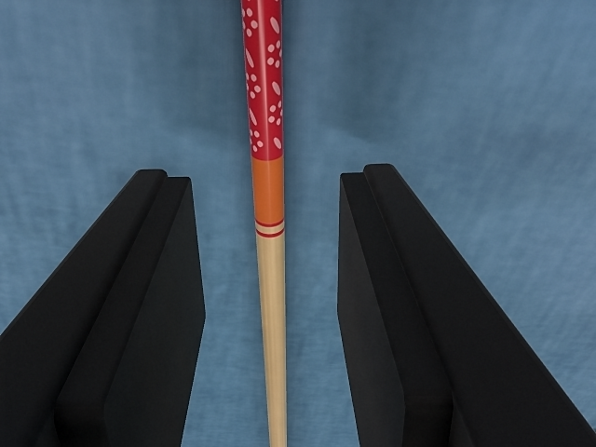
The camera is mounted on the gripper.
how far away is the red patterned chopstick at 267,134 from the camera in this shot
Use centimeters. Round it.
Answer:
9 cm, roughly.
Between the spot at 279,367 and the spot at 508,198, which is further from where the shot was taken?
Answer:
The more distant is the spot at 279,367.
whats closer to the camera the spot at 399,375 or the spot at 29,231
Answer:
The nearer one is the spot at 399,375.
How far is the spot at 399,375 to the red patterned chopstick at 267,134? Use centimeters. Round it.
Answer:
About 6 cm, straight-line.
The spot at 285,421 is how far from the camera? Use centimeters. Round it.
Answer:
It's about 15 cm away.
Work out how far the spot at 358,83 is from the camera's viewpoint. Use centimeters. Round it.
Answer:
Roughly 9 cm from the viewpoint.
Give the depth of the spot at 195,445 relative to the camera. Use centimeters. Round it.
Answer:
Around 16 cm.
